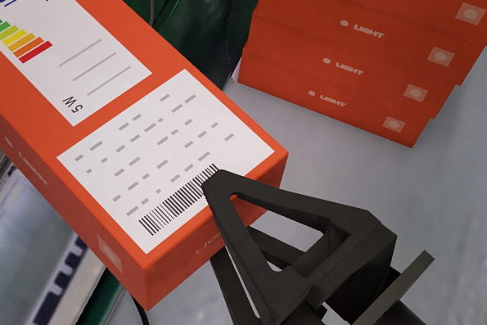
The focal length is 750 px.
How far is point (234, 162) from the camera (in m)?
0.36
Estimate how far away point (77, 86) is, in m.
0.38
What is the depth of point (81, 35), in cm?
39.5
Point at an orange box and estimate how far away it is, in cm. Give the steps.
Pixel: (92, 69)
Edges: (24, 175), (171, 44)
Span in the image = √((171 - 24)² + (175 - 44)²) = 197 px
Real span ≈ 10.5 cm
Depth = focal length · real span / span in the image = 750 · 10.5 / 197 = 40.0 cm
